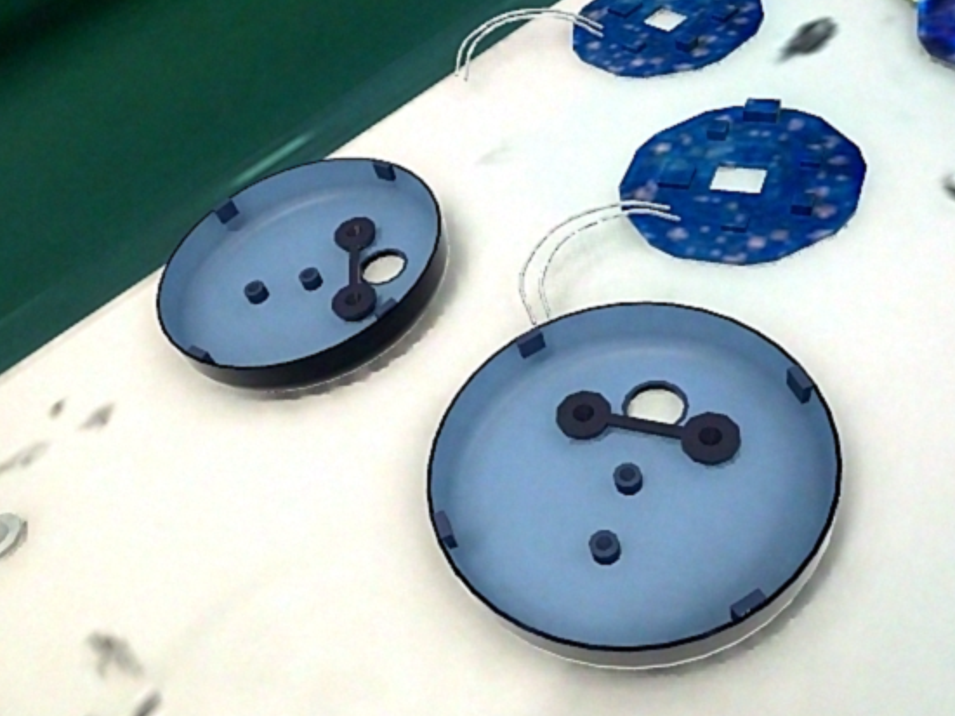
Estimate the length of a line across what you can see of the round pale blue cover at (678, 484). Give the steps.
Physical span ≈ 6.6 cm
Edge pixels: (427, 484), (839, 484)
Apparent span = 839 − 427 = 412 px
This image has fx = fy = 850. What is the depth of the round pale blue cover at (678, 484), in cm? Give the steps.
Distance = focal length × physical span / apparent span = 850 × 6.6 / 412 = 13.6 cm
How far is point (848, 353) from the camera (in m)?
0.153
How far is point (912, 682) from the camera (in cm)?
11.7
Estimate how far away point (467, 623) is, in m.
0.137
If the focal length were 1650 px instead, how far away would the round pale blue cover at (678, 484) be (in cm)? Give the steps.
Distance = focal length × physical span / apparent span = 1650 × 6.6 / 412 = 26.4 cm
